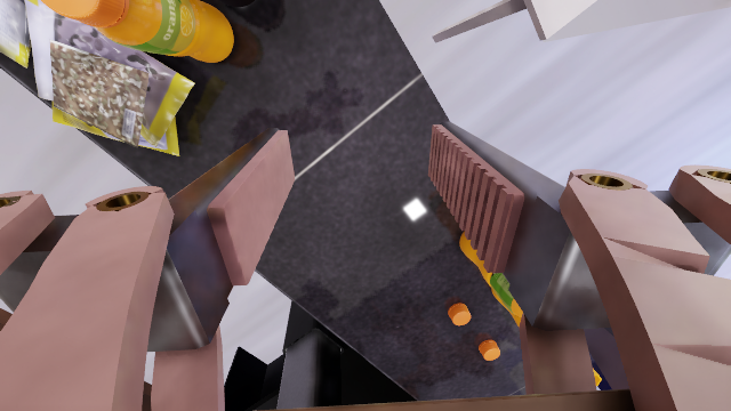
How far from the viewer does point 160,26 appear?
0.532ft

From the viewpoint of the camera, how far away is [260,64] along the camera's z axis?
0.29 meters

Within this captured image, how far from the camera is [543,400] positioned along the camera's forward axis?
0.02 m

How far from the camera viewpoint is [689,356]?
0.059 feet

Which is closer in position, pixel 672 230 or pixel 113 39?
pixel 672 230

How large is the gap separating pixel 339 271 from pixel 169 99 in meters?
0.28

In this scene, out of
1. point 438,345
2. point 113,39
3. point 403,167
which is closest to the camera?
point 113,39

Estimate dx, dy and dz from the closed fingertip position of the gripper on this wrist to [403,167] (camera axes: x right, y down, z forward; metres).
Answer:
(0.049, -0.027, 0.241)

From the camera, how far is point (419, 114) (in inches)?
12.76

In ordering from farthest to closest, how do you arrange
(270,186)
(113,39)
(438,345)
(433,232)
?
(438,345)
(433,232)
(113,39)
(270,186)

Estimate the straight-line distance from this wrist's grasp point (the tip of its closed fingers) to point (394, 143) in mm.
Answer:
237

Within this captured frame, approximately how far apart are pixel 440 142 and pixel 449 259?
13.79 inches

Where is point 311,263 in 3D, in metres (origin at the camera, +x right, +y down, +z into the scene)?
(-0.075, 0.080, 0.389)

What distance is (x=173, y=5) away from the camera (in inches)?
6.54

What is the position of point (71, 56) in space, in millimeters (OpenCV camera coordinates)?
(-234, -119, 223)

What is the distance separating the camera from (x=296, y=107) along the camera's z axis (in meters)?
0.31

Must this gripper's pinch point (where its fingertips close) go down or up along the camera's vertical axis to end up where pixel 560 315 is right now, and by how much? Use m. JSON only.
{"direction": "down", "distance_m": 0.040}

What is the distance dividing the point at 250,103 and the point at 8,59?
21.6 centimetres

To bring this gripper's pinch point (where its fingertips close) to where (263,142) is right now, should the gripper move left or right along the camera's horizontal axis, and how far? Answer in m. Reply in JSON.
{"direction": "left", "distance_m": 0.029}

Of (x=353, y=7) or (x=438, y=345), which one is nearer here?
(x=353, y=7)

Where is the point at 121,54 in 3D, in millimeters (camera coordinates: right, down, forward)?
(-203, -126, 233)

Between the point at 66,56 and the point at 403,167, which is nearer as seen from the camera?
the point at 66,56

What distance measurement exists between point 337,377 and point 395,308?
465 mm

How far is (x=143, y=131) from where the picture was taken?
0.26m

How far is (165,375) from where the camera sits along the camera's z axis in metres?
0.04

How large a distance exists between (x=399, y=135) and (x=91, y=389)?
0.33 meters

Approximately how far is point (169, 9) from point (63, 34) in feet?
0.47
